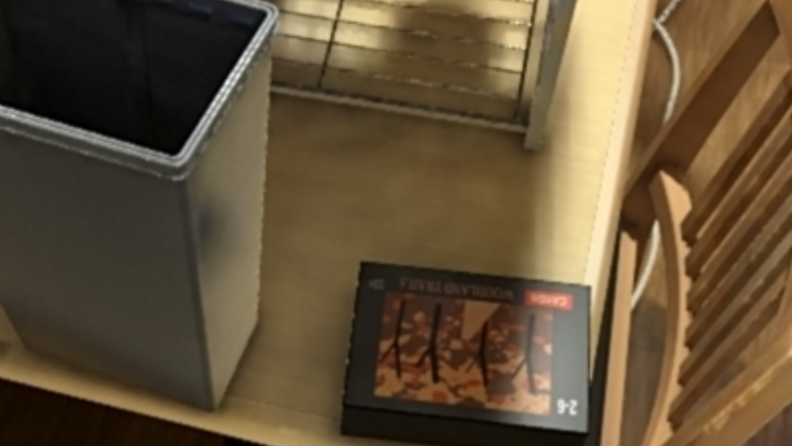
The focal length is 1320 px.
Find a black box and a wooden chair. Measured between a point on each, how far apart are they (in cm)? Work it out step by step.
Black box: at (410, 383), depth ~ 106.1 cm
Wooden chair: at (779, 262), depth ~ 117.2 cm
Offset in the image plane ~ 35.4 cm
Depth offset = 117.2 - 106.1 = 11.1 cm
Straight-line distance = sqrt(offset in the image plane**2 + depth offset**2) = sqrt(35.4**2 + 11.1**2) = 37.1 cm
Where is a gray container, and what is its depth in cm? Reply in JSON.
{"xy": [46, 167], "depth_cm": 84.9}
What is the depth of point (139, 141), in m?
1.015
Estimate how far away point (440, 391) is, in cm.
105.7
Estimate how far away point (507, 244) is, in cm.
119.2
